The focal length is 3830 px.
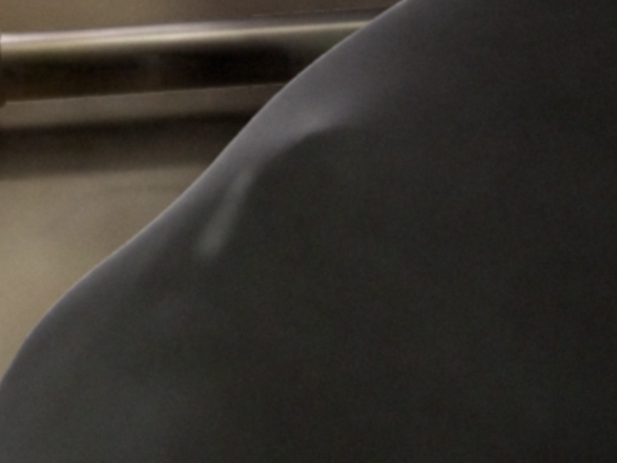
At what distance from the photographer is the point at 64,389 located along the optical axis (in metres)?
0.410

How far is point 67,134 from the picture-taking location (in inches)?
18.29

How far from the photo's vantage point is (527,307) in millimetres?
400

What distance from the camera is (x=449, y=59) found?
42.4 centimetres

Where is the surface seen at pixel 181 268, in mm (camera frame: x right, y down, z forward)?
(-14, 4, 411)

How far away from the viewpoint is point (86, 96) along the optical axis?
457 mm

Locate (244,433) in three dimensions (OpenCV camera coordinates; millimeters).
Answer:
(-7, 21, 399)

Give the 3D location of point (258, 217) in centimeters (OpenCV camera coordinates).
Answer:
(-0.5, -0.2, 40.7)

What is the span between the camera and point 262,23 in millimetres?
455

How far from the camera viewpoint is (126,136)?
0.464 metres

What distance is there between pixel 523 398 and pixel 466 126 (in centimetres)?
3.3

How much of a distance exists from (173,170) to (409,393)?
0.238ft

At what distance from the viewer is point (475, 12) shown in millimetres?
432

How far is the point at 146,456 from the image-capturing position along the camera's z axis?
1.313ft
